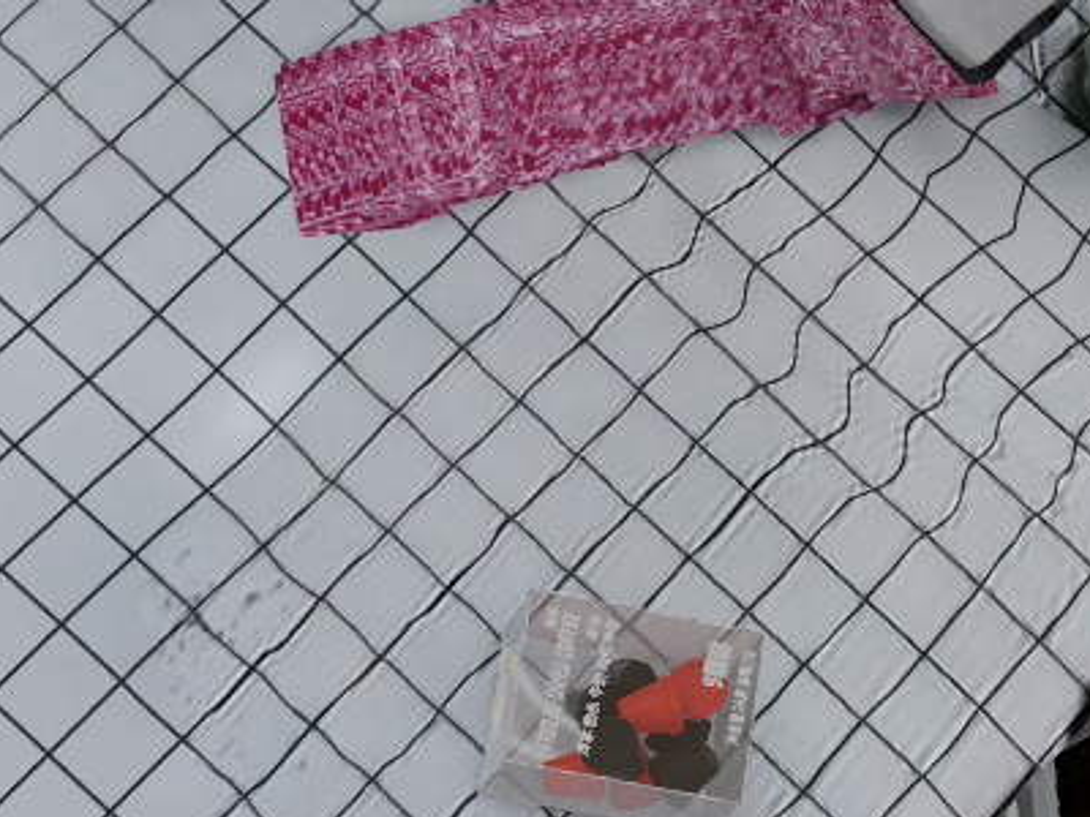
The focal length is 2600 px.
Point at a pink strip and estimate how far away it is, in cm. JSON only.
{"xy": [440, 104], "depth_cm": 130.2}
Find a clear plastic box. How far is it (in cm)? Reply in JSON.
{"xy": [674, 701], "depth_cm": 117.2}
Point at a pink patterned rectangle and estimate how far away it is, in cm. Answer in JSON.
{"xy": [832, 47], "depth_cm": 135.7}
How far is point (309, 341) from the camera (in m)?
1.263
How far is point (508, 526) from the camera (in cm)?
126.2
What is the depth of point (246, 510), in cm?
123.7
